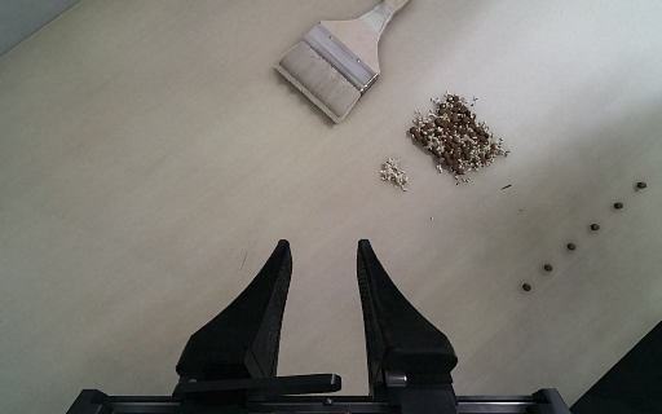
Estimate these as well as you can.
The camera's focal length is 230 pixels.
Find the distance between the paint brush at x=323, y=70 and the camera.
approximately 25.4 centimeters

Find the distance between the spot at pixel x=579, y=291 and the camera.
approximately 25.8 centimeters

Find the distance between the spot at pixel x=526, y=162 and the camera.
approximately 26.6 centimeters

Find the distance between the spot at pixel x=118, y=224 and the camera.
approximately 25.0 centimeters

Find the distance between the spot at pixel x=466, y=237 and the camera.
approximately 25.9 centimeters

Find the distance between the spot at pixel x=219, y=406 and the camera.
approximately 7.5 centimeters

